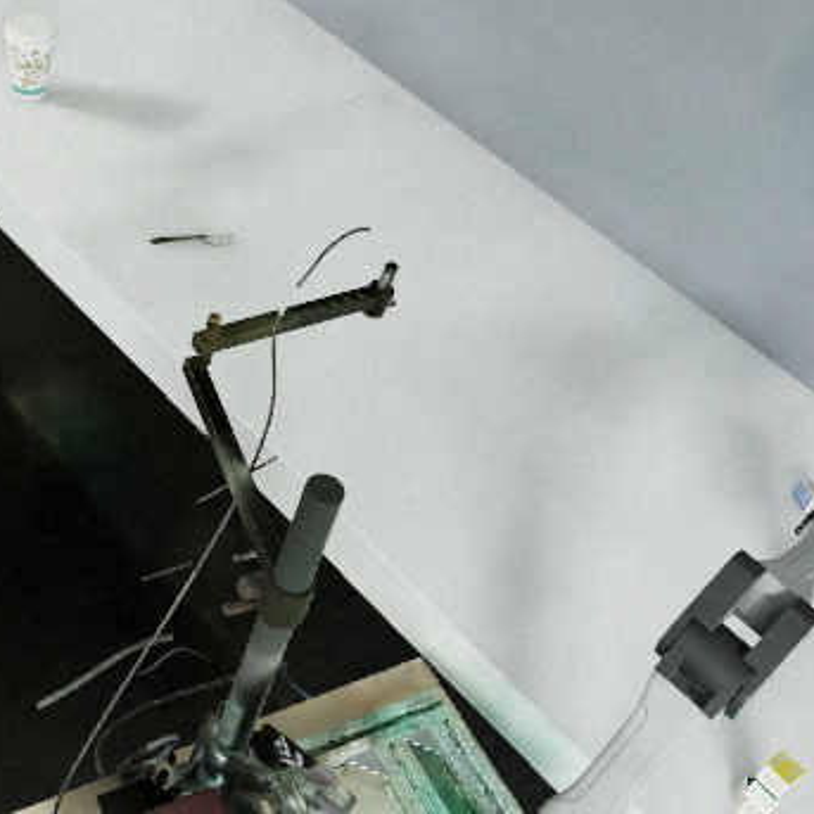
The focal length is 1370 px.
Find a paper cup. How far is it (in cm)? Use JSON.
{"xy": [27, 67], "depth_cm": 215.8}
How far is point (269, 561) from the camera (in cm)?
126.0
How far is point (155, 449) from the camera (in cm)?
311.0
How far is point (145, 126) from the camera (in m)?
2.212
